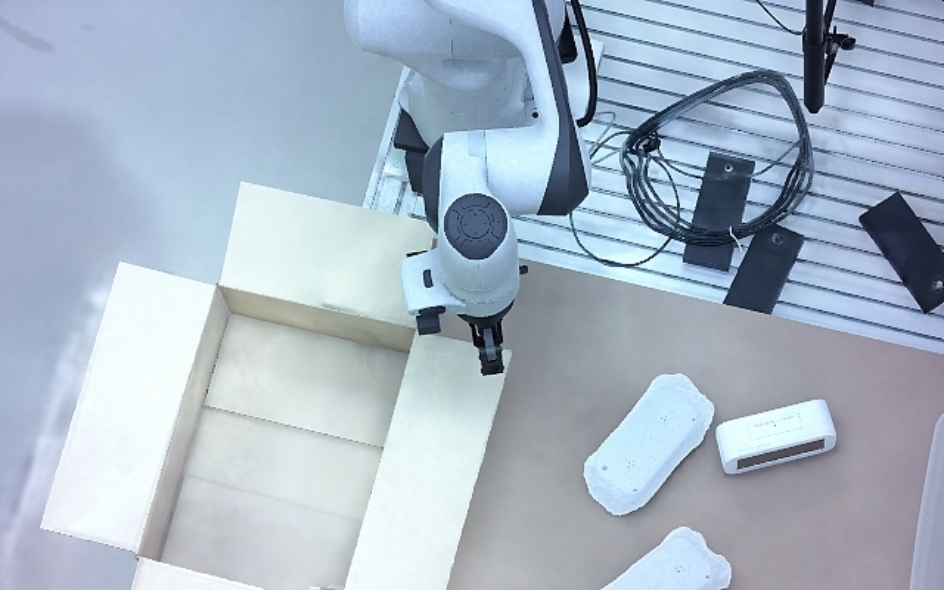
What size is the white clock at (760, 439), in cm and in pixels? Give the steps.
Actual span: about 14.0 cm
Opposite edges: (719, 450), (833, 422)
Span in pixels = sqrt((833 - 719)^2 + (450 - 422)^2) = 117 px
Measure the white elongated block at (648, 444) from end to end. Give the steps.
Actual span: about 18.3 cm
Opposite edges: (600, 503), (696, 388)
Span in pixels = sqrt((696 - 600)^2 + (503 - 388)^2) = 150 px
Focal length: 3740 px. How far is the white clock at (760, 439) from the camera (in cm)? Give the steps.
Depth = focal length * actual span / span in pixels = 3740 * 14.0 / 117 = 447.5 cm
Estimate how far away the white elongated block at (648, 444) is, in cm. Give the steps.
Depth = focal length * actual span / span in pixels = 3740 * 18.3 / 150 = 456.3 cm
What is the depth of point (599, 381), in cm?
457.4
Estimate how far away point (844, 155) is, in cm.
480.8
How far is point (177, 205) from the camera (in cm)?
563.8
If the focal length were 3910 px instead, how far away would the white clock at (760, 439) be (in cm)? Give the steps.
Depth = focal length * actual span / span in pixels = 3910 * 14.0 / 117 = 467.9 cm
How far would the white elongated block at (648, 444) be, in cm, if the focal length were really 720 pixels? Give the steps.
Depth = focal length * actual span / span in pixels = 720 * 18.3 / 150 = 87.8 cm
